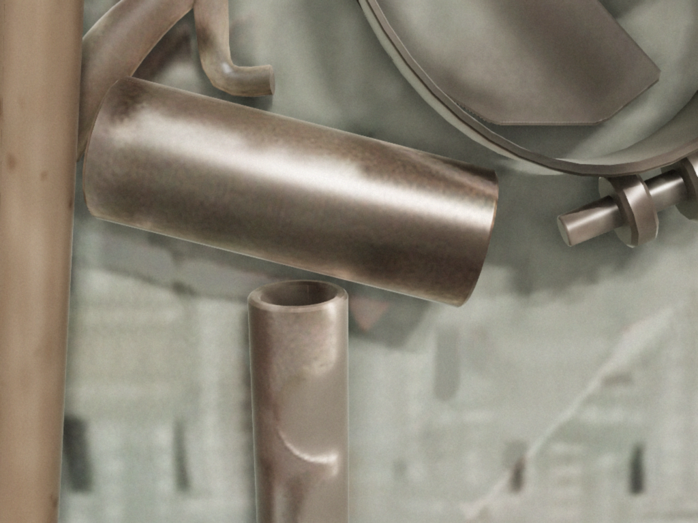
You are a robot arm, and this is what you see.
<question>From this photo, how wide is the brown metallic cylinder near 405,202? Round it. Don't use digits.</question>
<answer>Four centimetres</answer>
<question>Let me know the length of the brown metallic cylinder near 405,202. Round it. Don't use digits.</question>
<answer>Ten centimetres</answer>
